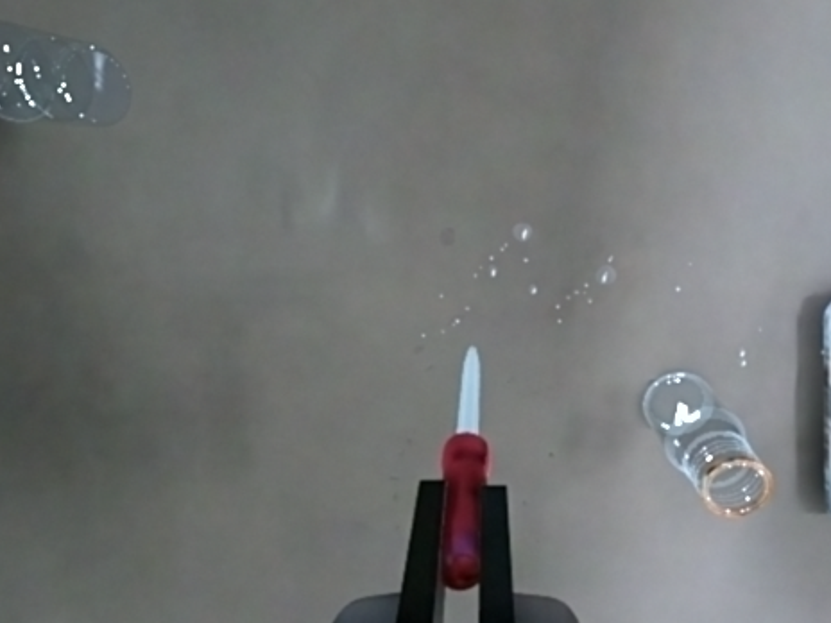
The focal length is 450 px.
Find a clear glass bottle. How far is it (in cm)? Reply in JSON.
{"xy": [711, 462], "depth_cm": 27.4}
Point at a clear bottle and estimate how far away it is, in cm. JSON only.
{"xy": [33, 58], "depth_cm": 25.0}
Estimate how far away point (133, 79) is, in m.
0.31
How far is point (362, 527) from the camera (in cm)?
41.5
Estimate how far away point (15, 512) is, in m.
0.43
